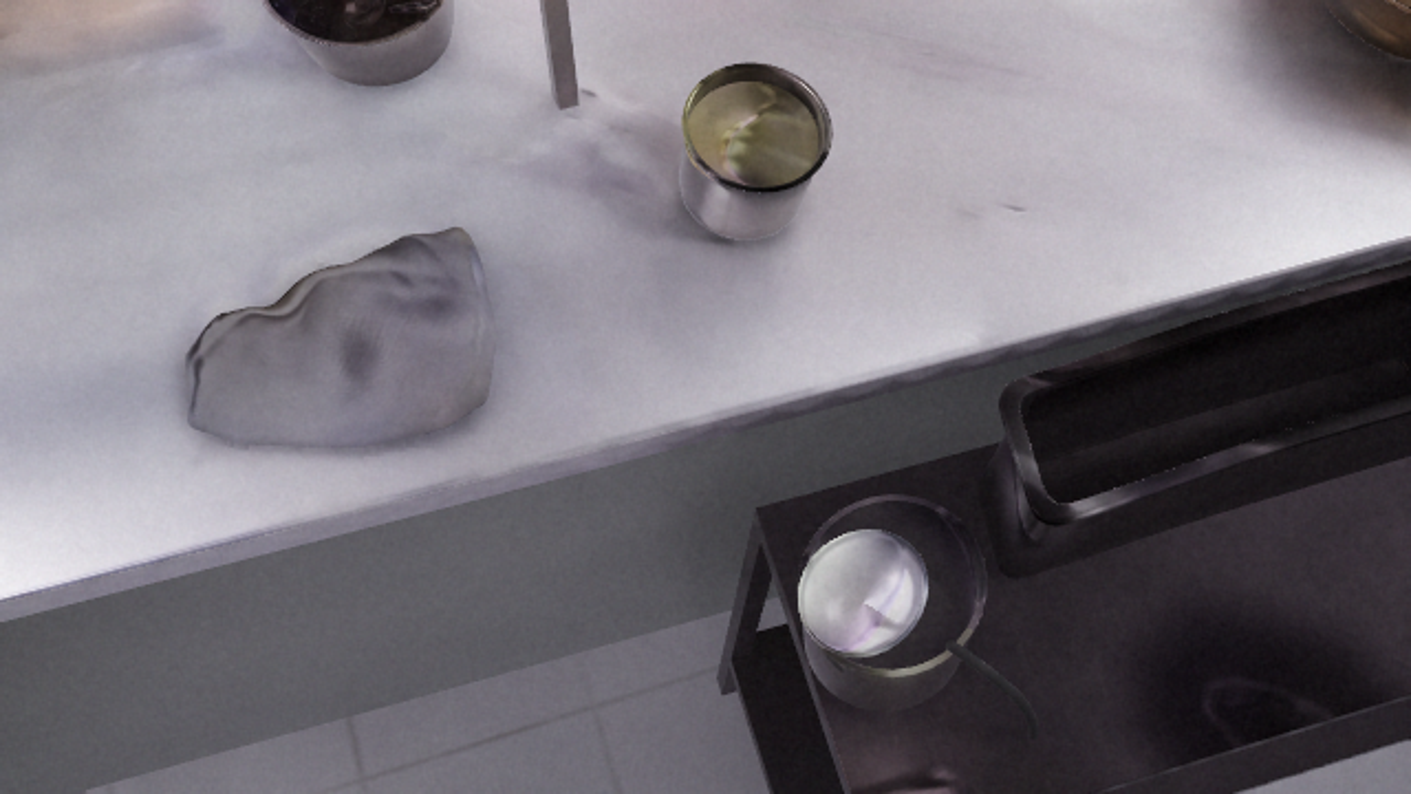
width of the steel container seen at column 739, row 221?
Maybe 0.12 meters.
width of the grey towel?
Maybe 0.16 meters.
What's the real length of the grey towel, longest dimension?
About 0.26 meters.
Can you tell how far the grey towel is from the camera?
Estimated at 1.41 meters.
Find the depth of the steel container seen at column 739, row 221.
1.47 meters.
